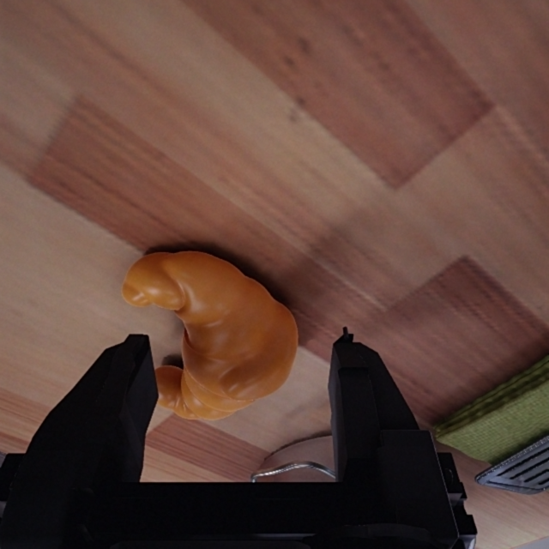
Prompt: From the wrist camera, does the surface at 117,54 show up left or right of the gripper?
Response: The answer is left.

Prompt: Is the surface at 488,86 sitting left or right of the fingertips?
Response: The answer is right.

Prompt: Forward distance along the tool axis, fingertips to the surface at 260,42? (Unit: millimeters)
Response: I'd say 20 mm.

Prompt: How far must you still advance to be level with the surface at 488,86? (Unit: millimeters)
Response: Approximately 20 mm.

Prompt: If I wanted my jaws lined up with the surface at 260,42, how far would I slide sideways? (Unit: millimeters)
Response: 6 mm right, roughly.

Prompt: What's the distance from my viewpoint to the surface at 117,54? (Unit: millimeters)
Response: 99 mm or so.

